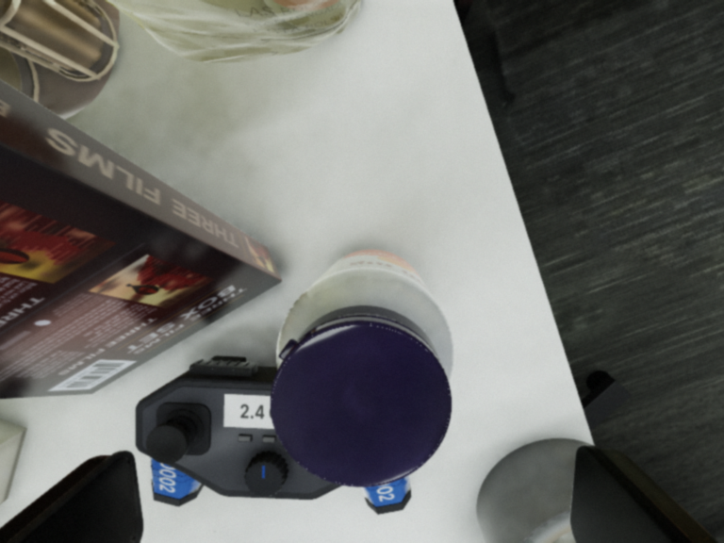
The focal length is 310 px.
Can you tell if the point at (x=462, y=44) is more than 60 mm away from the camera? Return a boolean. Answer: true
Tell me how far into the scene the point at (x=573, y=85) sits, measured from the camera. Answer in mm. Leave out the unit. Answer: 804
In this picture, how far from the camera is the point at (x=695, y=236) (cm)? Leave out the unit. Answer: 84.5
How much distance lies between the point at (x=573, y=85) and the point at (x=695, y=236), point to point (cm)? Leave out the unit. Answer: 58.0
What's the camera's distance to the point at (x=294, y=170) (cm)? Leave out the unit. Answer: 17.7
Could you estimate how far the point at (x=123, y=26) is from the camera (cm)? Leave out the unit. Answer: 17.1
